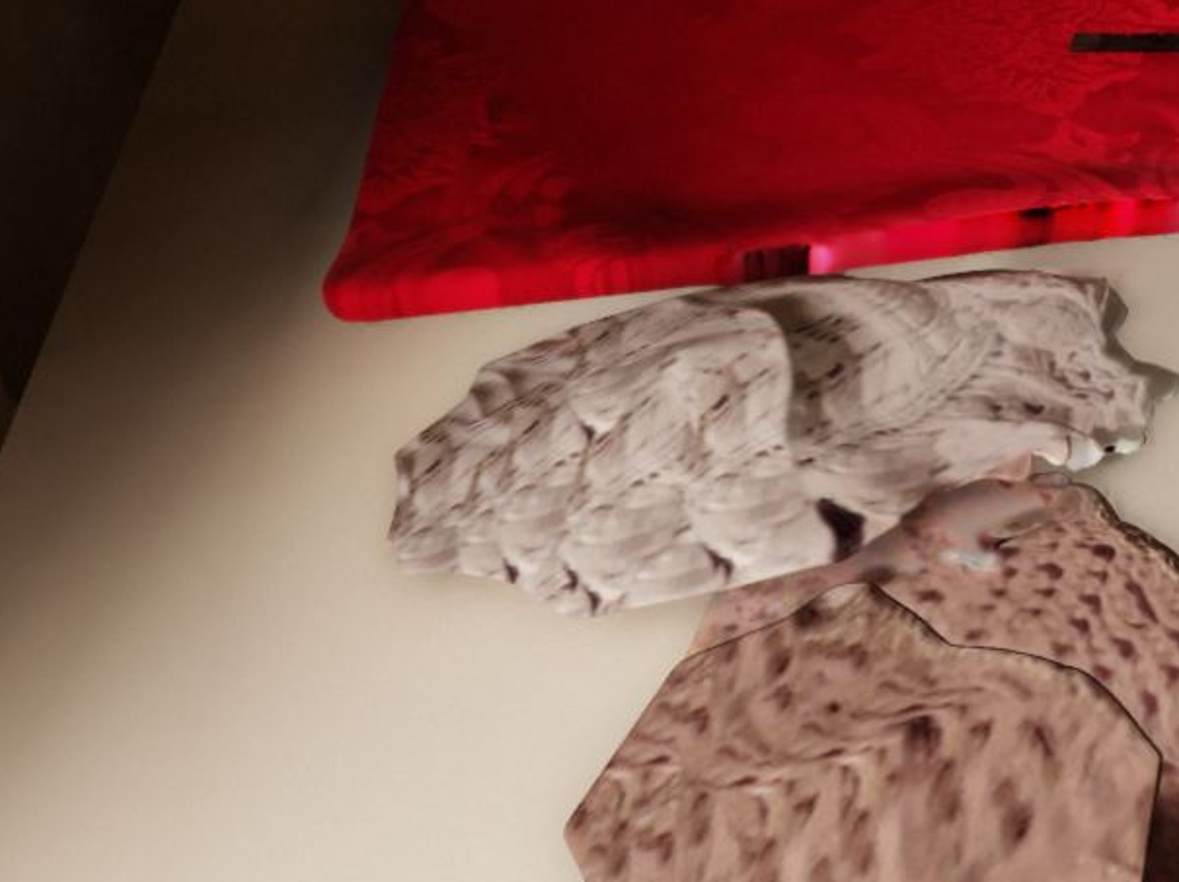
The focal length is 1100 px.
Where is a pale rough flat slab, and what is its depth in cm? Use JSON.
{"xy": [809, 394], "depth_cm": 39.7}
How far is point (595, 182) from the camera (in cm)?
57.0
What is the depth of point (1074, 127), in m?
0.51
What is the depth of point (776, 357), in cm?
40.9
